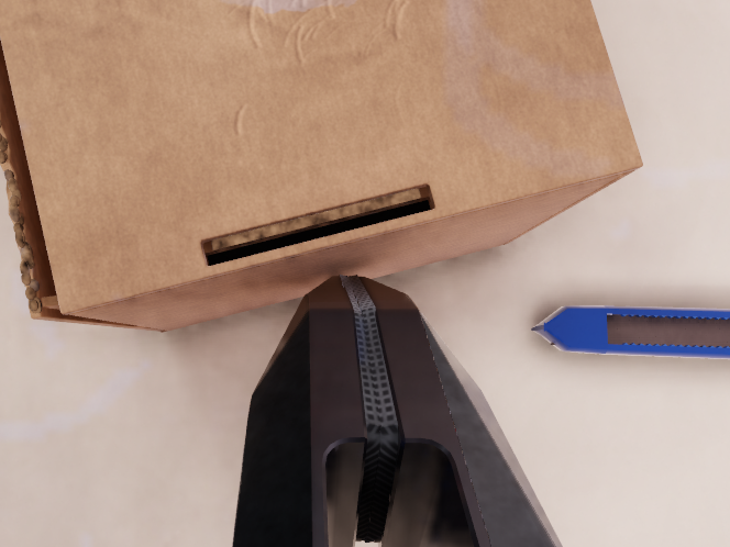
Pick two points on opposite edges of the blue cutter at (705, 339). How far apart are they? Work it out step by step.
True span ≈ 1.3 cm
Edge pixels: (705, 357), (707, 308)
Span in pixels = sqrt((707 - 705)^2 + (357 - 308)^2) = 49 px
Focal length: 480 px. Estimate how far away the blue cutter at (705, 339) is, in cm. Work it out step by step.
Distance = focal length * true span / span in pixels = 480 * 1.3 / 49 = 12.7 cm
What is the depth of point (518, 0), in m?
0.079
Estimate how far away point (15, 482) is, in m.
0.127
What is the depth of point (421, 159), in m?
0.076
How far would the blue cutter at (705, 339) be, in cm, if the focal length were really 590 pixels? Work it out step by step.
Distance = focal length * true span / span in pixels = 590 * 1.3 / 49 = 15.7 cm
